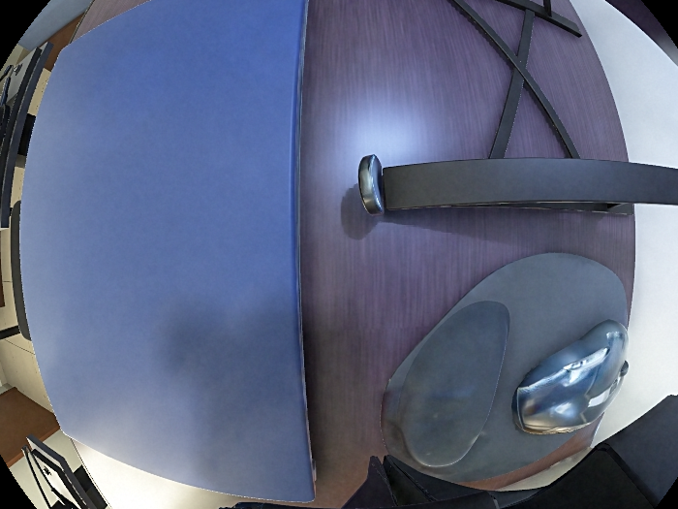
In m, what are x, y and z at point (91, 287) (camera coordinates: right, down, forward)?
(-0.140, 0.017, 0.109)

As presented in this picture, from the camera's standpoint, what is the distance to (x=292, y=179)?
112mm

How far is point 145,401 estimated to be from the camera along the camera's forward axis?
11.1cm

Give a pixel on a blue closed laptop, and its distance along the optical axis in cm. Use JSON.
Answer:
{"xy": [136, 165], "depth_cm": 10.8}

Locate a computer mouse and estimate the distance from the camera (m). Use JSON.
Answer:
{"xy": [596, 379], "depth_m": 0.101}

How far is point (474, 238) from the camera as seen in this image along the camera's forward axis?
0.134 meters

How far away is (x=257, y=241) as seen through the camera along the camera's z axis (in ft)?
0.365

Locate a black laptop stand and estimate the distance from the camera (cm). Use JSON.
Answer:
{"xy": [609, 178], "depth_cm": 7.7}

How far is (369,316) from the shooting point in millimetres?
134

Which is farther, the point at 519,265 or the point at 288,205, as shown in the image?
the point at 519,265

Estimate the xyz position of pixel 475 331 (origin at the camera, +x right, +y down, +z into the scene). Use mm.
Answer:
(69, 39, 122)

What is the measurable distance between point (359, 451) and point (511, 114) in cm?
22.6

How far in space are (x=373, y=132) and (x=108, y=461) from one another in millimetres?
342

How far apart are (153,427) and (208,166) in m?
0.150

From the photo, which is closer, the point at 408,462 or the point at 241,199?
the point at 241,199

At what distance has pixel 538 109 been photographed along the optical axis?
5.20 inches

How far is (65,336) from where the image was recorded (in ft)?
0.355

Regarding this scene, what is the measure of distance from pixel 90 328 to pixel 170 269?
3.05 inches

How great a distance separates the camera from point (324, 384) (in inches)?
5.29
